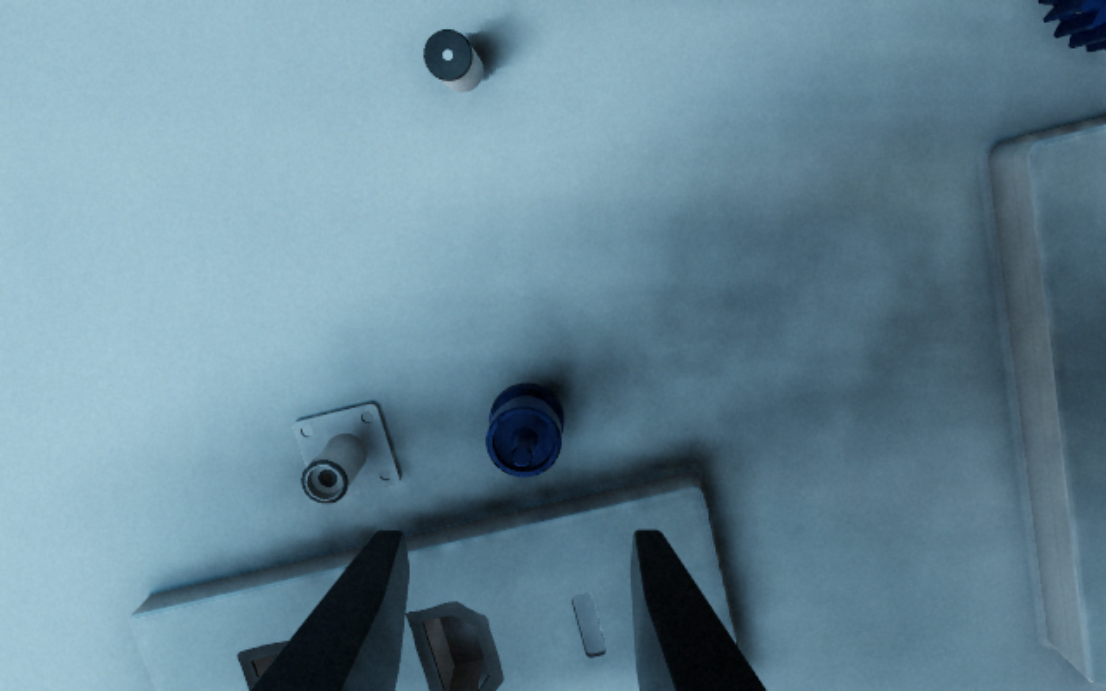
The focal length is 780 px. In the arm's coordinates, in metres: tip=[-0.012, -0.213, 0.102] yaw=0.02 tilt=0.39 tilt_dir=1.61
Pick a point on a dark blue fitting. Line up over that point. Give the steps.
Dark blue fitting: pixel (517, 429)
Going straight down, the gripper lands at: (528, 467)
Gap right in the picture ≈ -0.002 m
Gap up in the picture ≈ 0.013 m
Picture right, in the arm's axes = (cos(yaw), sin(yaw)) = (cos(0.02), sin(0.02)) = (1.000, 0.020)
Picture up, in the arm's axes = (-sin(yaw), cos(yaw)) = (-0.020, 1.000)
Move = gap right * picture right + gap up * picture up = -0.002 * (1.000, 0.020) + 0.013 * (-0.020, 1.000) = (-0.002, 0.013) m
Target = tip + move = (-0.012, -0.213) + (-0.002, 0.013) = (-0.014, -0.200) m
Length of the move = sqrt((-0.002)^2 + 0.013^2) = 0.013 m
Lined up to begin with (within 0.02 m)? 0.013 < 0.02, so yes
